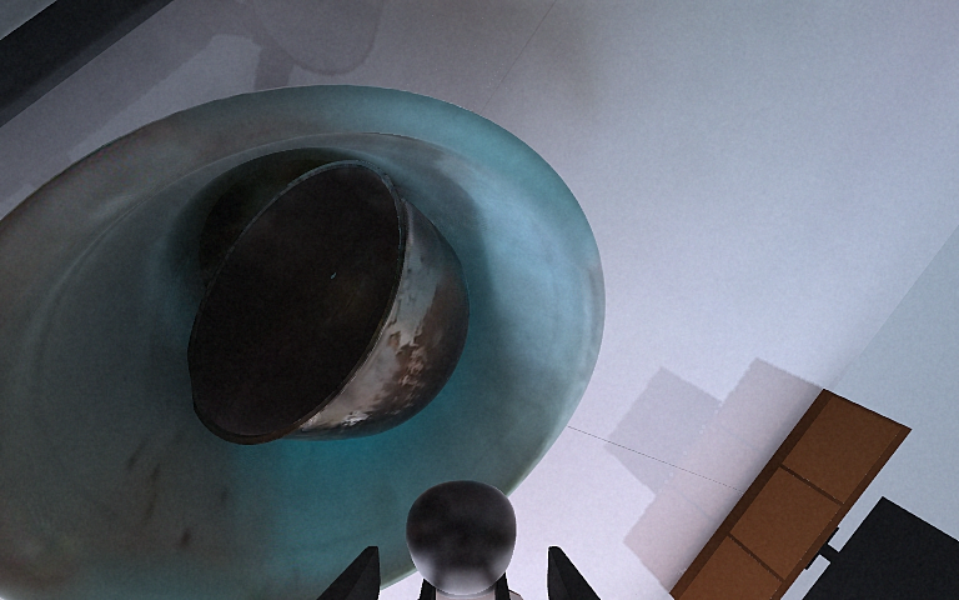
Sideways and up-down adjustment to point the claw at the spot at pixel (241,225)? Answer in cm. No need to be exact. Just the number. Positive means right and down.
-26, -11
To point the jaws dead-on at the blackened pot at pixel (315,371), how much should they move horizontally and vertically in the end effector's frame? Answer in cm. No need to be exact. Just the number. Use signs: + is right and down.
-20, 7
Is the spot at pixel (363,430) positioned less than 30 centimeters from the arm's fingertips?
Yes.
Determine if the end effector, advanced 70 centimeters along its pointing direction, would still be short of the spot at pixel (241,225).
No.
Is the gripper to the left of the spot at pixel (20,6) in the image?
No.
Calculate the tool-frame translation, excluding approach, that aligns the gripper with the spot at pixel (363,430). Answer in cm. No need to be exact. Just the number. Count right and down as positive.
-10, 7
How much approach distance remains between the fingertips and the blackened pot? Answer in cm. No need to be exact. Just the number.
33
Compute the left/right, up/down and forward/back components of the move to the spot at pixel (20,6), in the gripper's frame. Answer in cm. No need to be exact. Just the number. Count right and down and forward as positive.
-23, -21, 11
